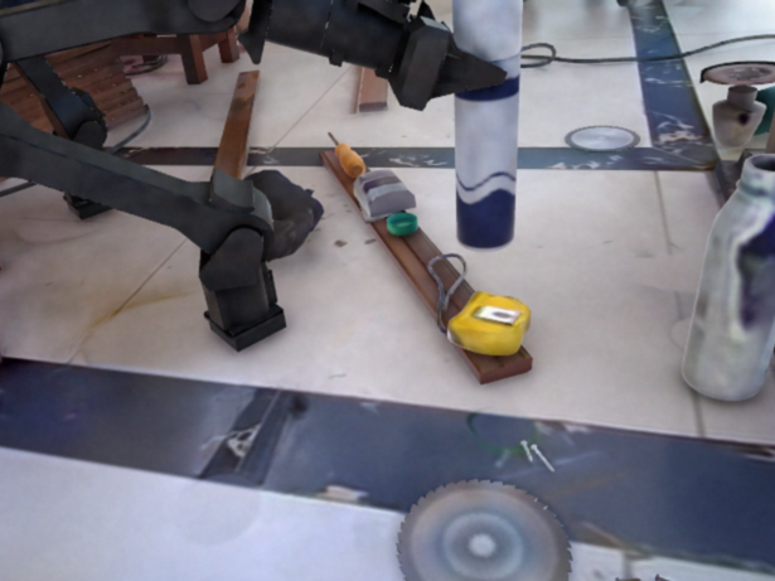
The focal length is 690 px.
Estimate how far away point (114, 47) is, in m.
1.616
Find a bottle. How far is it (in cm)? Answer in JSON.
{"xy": [747, 318], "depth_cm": 52.1}
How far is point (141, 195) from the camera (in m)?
0.623
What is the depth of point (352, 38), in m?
0.561
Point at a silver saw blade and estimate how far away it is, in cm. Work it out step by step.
Location: (459, 563)
Edge pixels: (399, 541), (569, 541)
Size in the image = 569 - 399 = 170 px
True size ≈ 11.7 cm
Depth = focal length · true size / size in the image = 690 · 11.7 / 170 = 47.5 cm
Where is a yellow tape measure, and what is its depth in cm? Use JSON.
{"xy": [494, 322], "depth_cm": 63.2}
